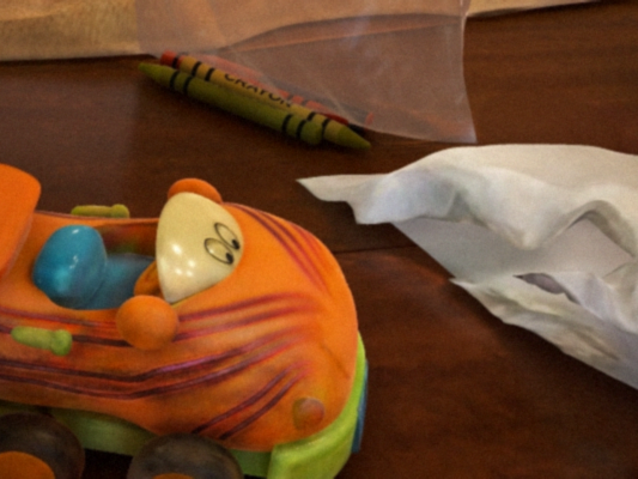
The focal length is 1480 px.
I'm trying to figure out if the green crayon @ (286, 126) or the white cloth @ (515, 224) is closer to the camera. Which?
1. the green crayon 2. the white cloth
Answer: 2. the white cloth
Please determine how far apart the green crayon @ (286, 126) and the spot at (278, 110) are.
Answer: 0.8 centimetres.
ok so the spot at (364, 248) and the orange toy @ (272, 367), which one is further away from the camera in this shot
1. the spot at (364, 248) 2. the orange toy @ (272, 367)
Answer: 1. the spot at (364, 248)
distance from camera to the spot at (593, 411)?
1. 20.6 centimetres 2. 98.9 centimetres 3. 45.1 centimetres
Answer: 3. 45.1 centimetres
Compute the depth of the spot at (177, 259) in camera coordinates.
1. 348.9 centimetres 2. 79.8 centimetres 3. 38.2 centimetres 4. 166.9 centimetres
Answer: 3. 38.2 centimetres
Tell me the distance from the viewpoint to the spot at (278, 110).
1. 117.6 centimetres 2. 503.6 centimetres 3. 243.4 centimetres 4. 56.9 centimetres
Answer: 4. 56.9 centimetres
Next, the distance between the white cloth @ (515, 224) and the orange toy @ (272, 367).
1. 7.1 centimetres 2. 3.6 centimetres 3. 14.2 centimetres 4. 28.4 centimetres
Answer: 3. 14.2 centimetres
